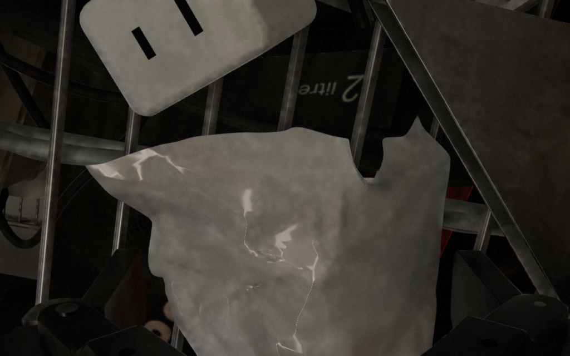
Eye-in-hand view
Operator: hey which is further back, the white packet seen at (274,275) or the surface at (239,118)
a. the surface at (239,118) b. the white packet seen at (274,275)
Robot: a
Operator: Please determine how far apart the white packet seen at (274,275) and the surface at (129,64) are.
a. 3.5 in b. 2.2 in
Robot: b
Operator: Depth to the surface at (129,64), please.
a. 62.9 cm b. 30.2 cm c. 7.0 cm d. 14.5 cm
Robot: d
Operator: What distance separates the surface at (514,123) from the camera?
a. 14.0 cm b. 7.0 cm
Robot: a
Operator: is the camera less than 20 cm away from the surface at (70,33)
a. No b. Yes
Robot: b
